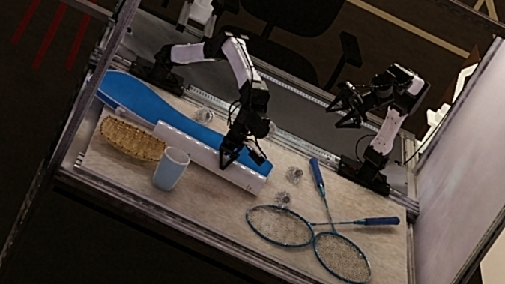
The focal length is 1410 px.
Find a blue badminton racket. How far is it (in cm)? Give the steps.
Location: (353, 244)
Opposite edges: (317, 233), (367, 283)
Span in pixels = √((367 - 317)² + (283 - 233)²) = 71 px
True span ≈ 23.2 cm
Depth = focal length × true span / span in pixels = 1410 × 23.2 / 71 = 460.7 cm
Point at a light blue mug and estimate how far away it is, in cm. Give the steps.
Location: (169, 174)
Opposite edges: (160, 188), (180, 149)
Span in pixels = √((180 - 160)² + (188 - 149)²) = 44 px
True span ≈ 13.1 cm
Depth = focal length × true span / span in pixels = 1410 × 13.1 / 44 = 419.8 cm
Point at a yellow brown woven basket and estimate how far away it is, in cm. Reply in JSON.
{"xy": [125, 126], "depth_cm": 441.4}
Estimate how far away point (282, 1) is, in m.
6.188
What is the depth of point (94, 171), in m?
4.174
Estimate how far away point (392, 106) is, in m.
4.697
